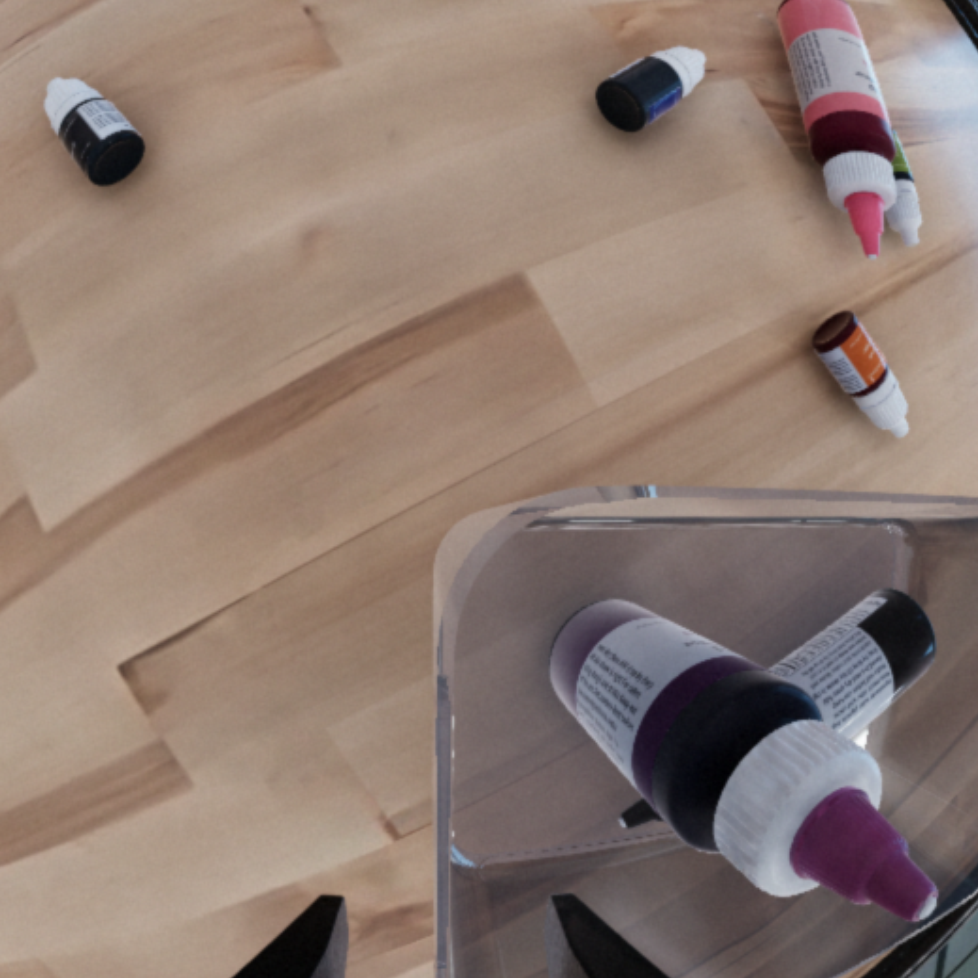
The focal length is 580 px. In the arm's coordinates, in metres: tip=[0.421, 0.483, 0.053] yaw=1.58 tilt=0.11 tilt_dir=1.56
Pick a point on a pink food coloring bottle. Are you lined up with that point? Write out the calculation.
Pink food coloring bottle: at (805, 31)
Spot straight below the gripper: (442, 905)
Offset right in the picture: about 0.145 m
Offset up in the picture: about 0.243 m
Picture right, in the arm's axes = (cos(yaw), sin(yaw)) = (cos(1.58), sin(1.58)) = (-0.009, 1.000)
Picture up, in the arm's axes = (-sin(yaw), cos(yaw)) = (-1.000, -0.009)
Move = offset right * picture right + offset up * picture up = 0.145 * (-0.009, 1.000) + 0.243 * (-1.000, -0.009) = (-0.244, 0.143) m
New position = tip + move = (0.421, 0.483) + (-0.244, 0.143) = (0.177, 0.626) m
Distance to move = sqrt((-0.244)^2 + 0.143^2) = 0.283 m
Lined up (within 0.02 m)? 0.283 >= 0.02, so no
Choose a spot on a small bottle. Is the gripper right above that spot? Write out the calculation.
Small bottle: at (641, 97)
Spot straight below the gripper: (442, 905)
Offset right in the picture: about 0.066 m
Offset up in the picture: about 0.181 m
Picture right, in the arm's axes = (cos(yaw), sin(yaw)) = (cos(1.58), sin(1.58)) = (-0.009, 1.000)
Picture up, in the arm's axes = (-sin(yaw), cos(yaw)) = (-1.000, -0.009)
Move = offset right * picture right + offset up * picture up = 0.066 * (-0.009, 1.000) + 0.181 * (-1.000, -0.009) = (-0.182, 0.064) m
New position = tip + move = (0.421, 0.483) + (-0.182, 0.064) = (0.239, 0.547) m
Distance to move = sqrt((-0.182)^2 + 0.064^2) = 0.193 m
Lined up (within 0.02 m)? 0.193 >= 0.02, so no
